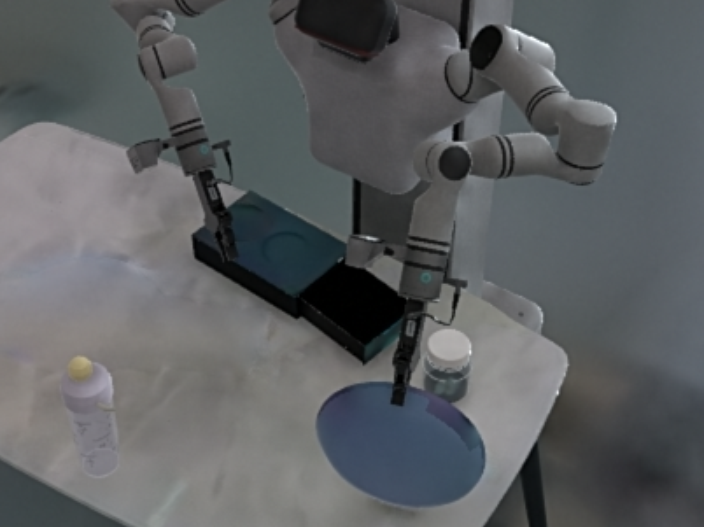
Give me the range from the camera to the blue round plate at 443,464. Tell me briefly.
The range from the camera to the blue round plate at 443,464 is 201 centimetres.
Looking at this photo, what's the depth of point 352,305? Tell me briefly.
Looking through the camera, point 352,305 is about 249 centimetres away.
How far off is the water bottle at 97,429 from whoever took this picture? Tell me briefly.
In this image, the depth of the water bottle at 97,429 is roughly 216 centimetres.
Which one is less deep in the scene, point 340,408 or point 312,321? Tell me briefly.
Of point 312,321 and point 340,408, the one nearer the lens is point 340,408.
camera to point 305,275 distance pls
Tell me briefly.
The z-distance from the camera to point 305,275 is 247 centimetres.
